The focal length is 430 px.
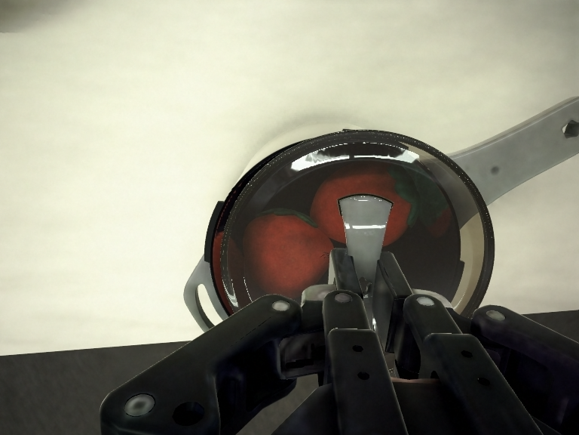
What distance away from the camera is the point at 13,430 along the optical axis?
1.277 metres

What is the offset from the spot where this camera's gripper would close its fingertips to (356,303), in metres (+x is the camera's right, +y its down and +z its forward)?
(-0.009, 0.003, -0.050)

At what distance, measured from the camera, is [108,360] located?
1.203 m

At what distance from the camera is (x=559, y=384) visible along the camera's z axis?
0.106 m

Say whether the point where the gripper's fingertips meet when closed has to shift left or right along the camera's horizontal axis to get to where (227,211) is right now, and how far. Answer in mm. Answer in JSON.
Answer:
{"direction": "left", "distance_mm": 59}

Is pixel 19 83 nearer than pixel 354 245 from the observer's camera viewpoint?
No

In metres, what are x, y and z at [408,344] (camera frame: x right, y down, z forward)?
(0.035, 0.037, 0.127)

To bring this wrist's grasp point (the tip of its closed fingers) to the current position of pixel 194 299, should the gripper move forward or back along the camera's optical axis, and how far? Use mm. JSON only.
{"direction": "forward", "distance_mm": 35}

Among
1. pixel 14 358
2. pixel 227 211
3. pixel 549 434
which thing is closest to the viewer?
pixel 549 434

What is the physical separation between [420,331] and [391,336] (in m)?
0.027

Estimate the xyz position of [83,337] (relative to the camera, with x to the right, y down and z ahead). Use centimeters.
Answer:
(-14.4, 8.4, 30.2)

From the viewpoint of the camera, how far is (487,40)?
0.241 meters

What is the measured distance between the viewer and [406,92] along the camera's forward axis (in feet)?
0.819

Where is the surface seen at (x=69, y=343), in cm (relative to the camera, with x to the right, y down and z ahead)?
(-15.4, 8.8, 30.3)

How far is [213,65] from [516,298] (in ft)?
0.809

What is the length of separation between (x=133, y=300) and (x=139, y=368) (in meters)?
1.040

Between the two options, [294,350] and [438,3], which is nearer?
[294,350]

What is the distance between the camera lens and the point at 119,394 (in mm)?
86

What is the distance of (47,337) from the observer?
301 millimetres

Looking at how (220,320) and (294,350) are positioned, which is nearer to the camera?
(294,350)

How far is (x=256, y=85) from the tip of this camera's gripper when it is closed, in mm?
132

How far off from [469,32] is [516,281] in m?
0.161

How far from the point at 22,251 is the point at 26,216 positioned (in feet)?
0.081

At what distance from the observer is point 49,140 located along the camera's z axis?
258 mm

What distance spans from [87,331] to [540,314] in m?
1.208

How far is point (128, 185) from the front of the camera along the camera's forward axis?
0.267 metres

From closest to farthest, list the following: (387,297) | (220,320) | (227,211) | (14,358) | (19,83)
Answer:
(387,297) → (227,211) → (19,83) → (220,320) → (14,358)
